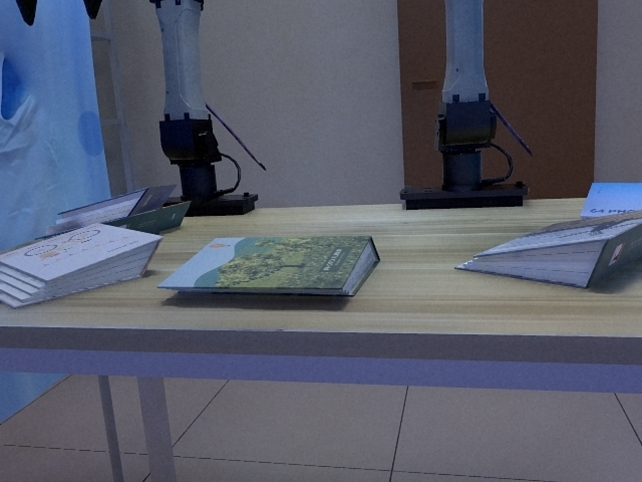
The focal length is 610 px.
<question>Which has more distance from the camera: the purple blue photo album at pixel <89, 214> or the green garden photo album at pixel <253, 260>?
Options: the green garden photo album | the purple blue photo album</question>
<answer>the purple blue photo album</answer>
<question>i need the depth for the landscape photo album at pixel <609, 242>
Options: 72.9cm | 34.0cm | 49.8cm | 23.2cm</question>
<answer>49.8cm</answer>
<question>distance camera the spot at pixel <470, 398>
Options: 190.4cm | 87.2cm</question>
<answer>190.4cm</answer>
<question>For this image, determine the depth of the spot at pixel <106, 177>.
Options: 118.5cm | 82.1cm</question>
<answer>118.5cm</answer>
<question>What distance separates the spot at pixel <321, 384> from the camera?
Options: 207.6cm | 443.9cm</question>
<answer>207.6cm</answer>
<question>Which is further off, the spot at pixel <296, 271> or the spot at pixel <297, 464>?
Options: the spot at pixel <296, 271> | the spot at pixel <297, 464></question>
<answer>the spot at pixel <297, 464></answer>
